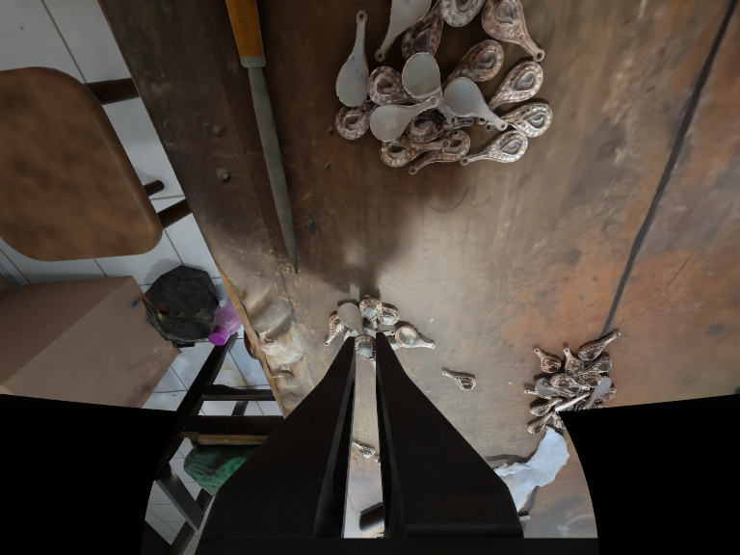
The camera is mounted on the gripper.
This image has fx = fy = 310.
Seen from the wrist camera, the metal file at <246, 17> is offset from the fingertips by 32 millimetres to the left.
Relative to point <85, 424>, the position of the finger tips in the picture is higher.
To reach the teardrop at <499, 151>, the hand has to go right.
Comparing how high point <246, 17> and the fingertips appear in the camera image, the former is higher.
